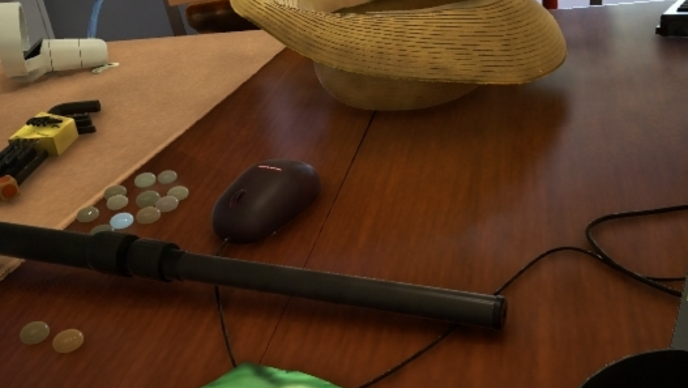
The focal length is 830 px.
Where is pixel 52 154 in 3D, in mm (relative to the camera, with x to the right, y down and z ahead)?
(-285, -38, 808)

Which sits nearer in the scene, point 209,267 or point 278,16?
point 209,267

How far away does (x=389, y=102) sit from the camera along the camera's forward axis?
0.772 m

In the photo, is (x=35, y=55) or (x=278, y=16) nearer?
(x=278, y=16)

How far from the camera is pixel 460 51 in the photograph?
2.257 ft

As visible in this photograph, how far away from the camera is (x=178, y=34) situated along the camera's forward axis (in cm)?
124.2

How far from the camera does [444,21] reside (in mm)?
700

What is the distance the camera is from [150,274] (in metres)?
0.551

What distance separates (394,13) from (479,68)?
89mm

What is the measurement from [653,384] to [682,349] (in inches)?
0.76

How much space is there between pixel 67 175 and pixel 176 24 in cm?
52.4

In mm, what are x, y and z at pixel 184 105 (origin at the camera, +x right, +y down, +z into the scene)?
(-172, -96, 894)

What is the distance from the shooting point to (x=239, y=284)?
1.733ft

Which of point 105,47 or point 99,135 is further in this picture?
point 105,47

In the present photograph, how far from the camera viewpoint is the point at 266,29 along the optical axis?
0.718m

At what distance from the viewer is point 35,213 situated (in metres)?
0.704

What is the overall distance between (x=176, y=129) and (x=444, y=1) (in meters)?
0.306
